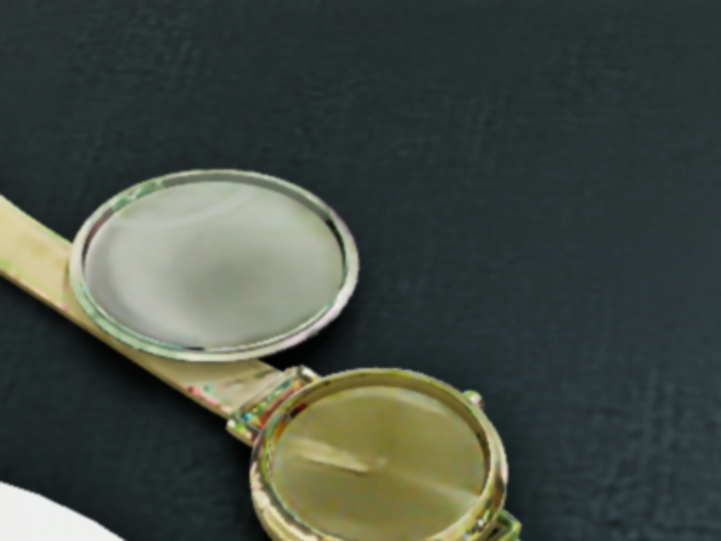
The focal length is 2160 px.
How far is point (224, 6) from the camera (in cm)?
33.5
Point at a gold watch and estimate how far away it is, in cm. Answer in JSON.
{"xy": [322, 496], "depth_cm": 26.0}
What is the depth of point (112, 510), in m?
0.269
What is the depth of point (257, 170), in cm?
30.9
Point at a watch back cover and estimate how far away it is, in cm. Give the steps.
Location: (156, 241)
Endpoints: (69, 266), (357, 266)
Size in the image = 357 - 69 = 288 px
Real size ~ 3.9 cm
Distance from the camera = focal length * real size / size in the image = 2160 * 3.9 / 288 = 29.2 cm
